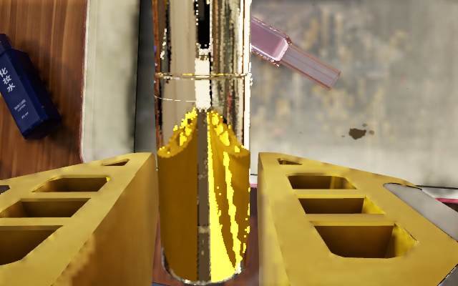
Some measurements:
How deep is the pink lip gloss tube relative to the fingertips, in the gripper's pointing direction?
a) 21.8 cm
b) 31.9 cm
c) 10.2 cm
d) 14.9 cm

d

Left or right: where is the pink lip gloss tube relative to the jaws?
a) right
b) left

a

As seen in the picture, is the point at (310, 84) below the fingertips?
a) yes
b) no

b

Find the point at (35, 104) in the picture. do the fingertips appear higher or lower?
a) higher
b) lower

b

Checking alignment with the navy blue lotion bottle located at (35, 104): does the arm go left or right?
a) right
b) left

b

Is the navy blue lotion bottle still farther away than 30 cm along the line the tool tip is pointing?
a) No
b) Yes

a

